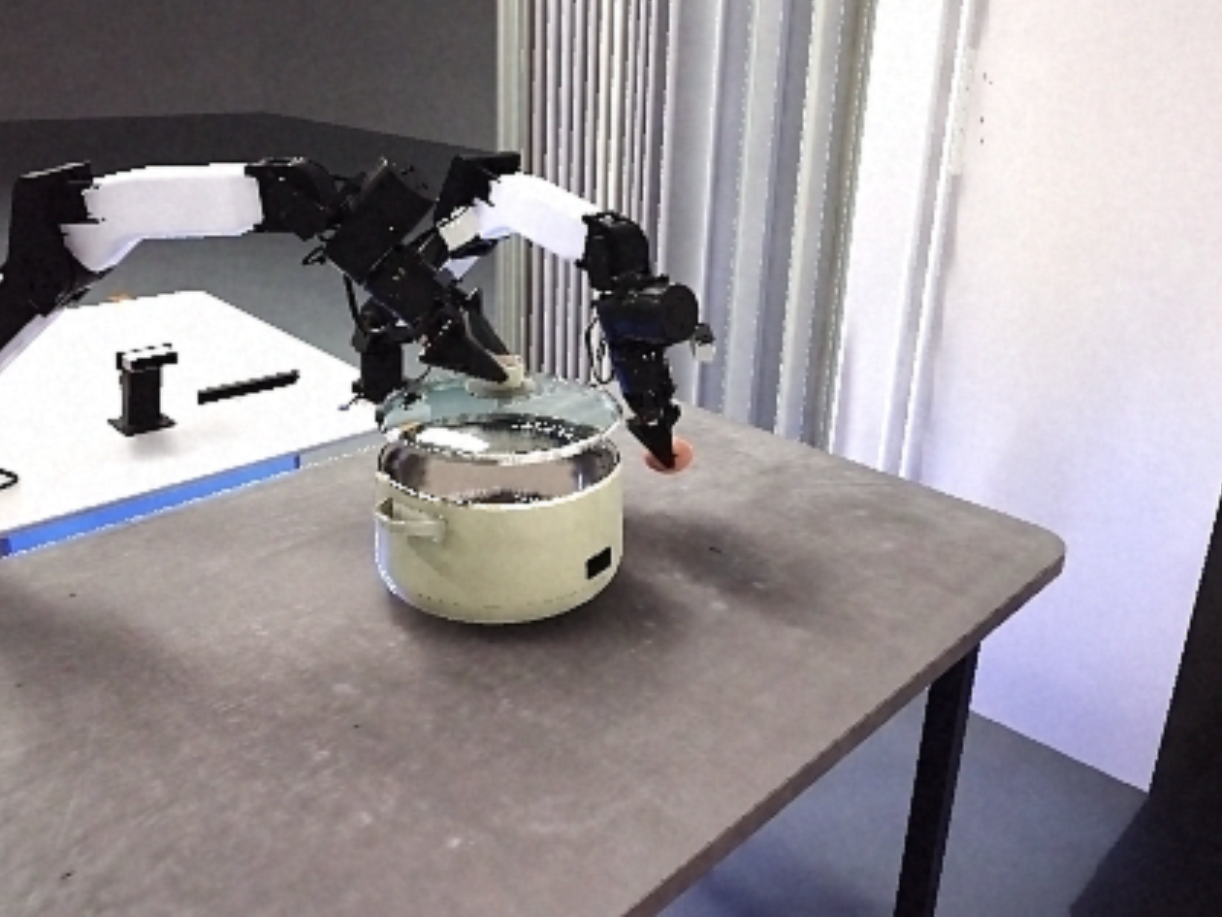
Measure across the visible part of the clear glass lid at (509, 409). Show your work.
Physical span: about 23.8 cm
Edges: (375, 409), (622, 409)
Apparent span = 622 - 375 = 247 px
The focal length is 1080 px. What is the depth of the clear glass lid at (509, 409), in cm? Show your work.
Depth = focal length * physical span / apparent span = 1080 * 23.8 / 247 = 104.1 cm
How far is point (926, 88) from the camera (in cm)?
194.5
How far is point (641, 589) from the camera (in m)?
1.096
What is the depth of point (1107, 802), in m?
1.948
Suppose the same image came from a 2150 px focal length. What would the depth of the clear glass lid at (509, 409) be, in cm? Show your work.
Depth = focal length * physical span / apparent span = 2150 * 23.8 / 247 = 207.2 cm
